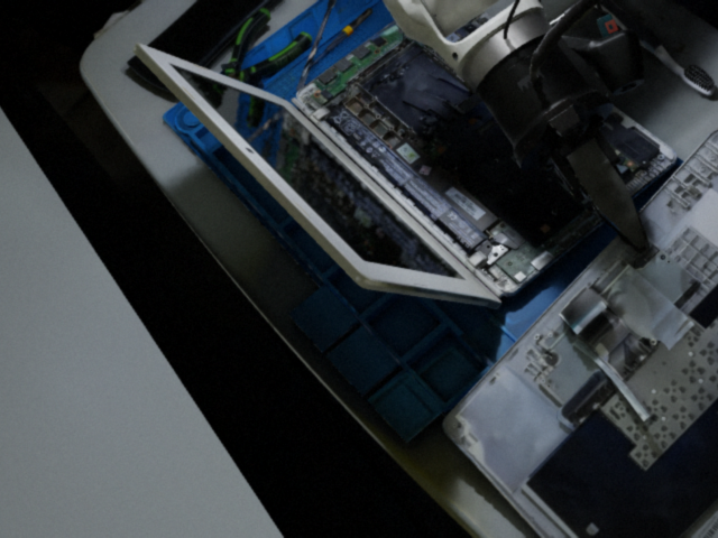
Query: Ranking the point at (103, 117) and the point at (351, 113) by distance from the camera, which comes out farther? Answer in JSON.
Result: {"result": "point at (103, 117)"}
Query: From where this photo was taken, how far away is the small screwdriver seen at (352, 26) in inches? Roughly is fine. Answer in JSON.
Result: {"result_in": 38}
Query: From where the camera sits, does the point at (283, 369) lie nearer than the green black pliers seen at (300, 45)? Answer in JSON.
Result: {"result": false}
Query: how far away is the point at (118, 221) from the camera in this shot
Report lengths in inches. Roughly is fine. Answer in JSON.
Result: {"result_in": 71}
